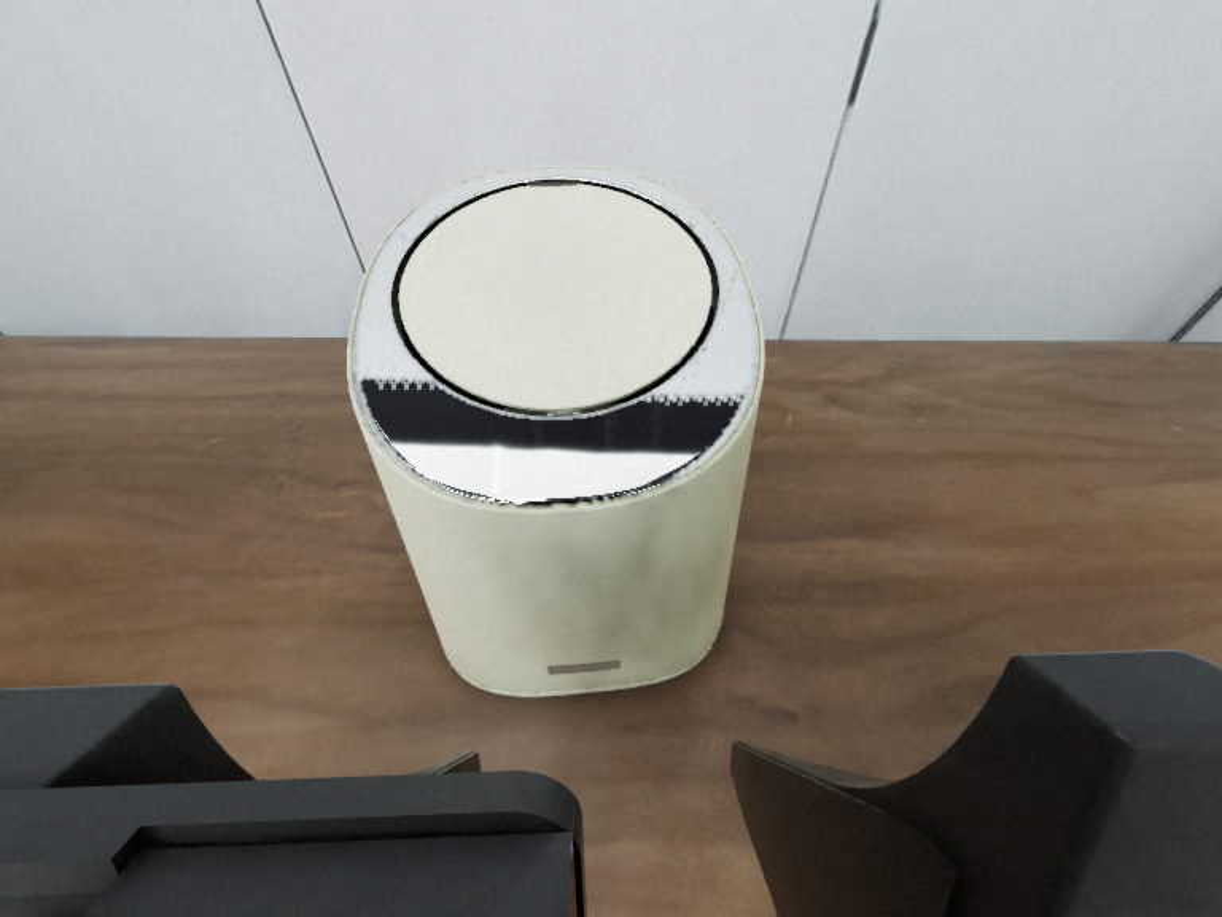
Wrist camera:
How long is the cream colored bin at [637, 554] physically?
approximately 19.9 centimeters

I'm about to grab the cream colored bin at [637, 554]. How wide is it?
approximately 10.5 centimeters

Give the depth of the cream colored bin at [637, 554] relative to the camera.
approximately 13.2 centimeters

